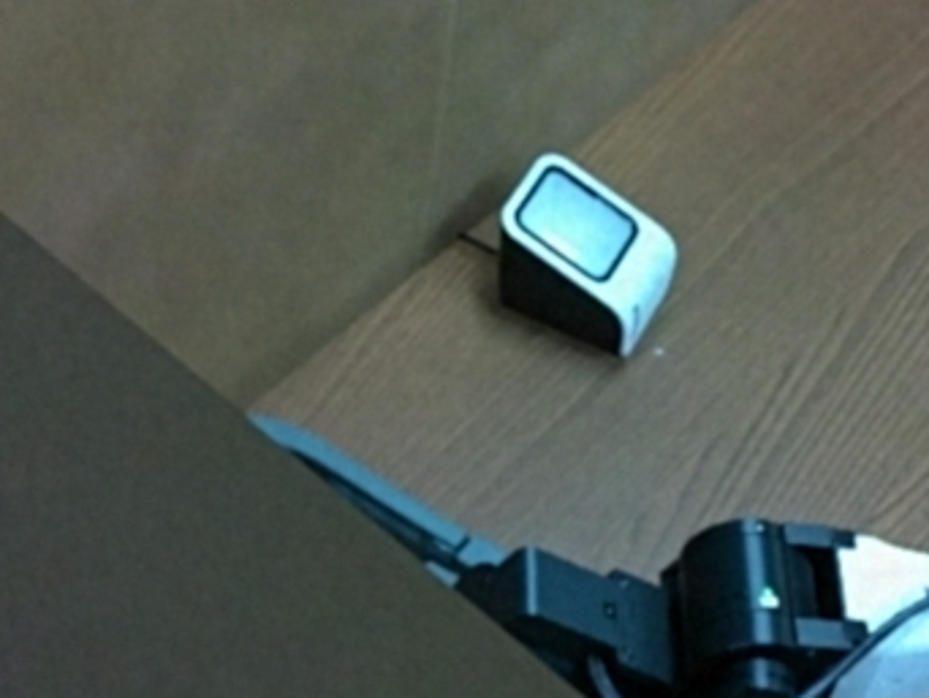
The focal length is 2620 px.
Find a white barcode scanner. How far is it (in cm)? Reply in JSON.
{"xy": [593, 294], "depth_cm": 178.5}
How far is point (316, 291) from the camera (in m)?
1.76
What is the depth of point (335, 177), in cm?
170.3
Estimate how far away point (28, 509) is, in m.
0.93
